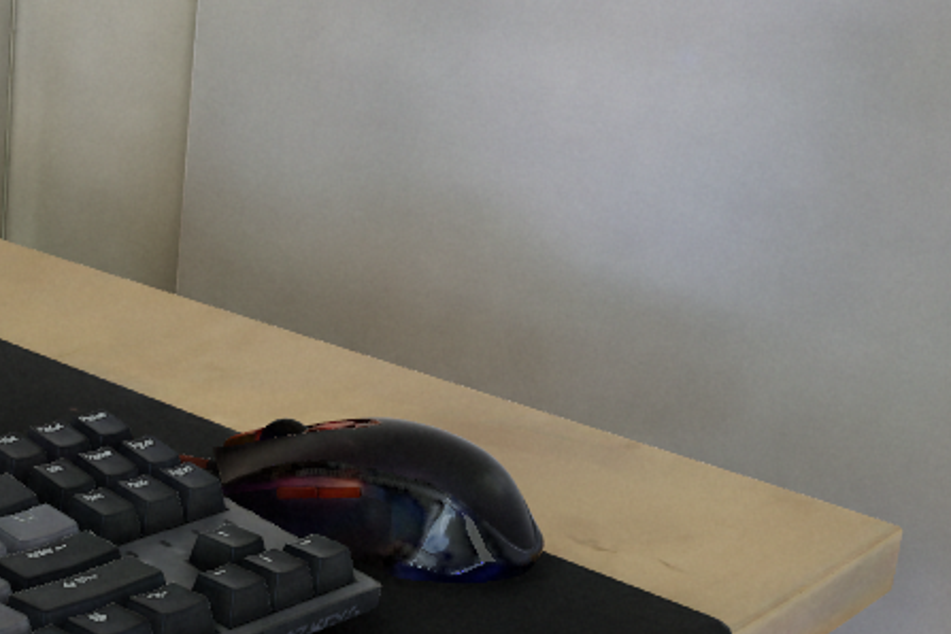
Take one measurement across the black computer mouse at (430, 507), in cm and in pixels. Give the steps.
Physical size: about 11.6 cm
Edges: (247, 432), (540, 553)
Size in pixels = sqrt((540 - 247)^2 + (553 - 432)^2) = 317 px
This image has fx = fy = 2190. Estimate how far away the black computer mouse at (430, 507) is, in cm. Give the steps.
Distance from the camera = focal length * physical size / size in pixels = 2190 * 11.6 / 317 = 80.1 cm
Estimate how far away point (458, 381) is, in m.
1.350
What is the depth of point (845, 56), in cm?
115.0
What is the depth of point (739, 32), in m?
1.185
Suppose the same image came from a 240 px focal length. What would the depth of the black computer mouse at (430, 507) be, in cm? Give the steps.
Distance from the camera = focal length * physical size / size in pixels = 240 * 11.6 / 317 = 8.8 cm
